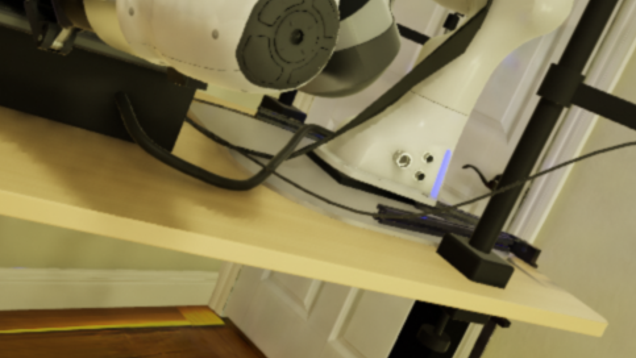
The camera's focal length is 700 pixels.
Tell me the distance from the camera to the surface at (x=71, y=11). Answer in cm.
Looks like 52.5 cm.
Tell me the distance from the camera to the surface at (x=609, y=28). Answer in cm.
Looks like 165.5 cm.
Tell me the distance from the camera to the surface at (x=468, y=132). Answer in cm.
Looks like 187.6 cm.
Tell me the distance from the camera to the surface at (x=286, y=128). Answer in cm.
Looks like 122.3 cm.
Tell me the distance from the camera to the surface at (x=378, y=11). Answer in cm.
Looks like 50.5 cm.
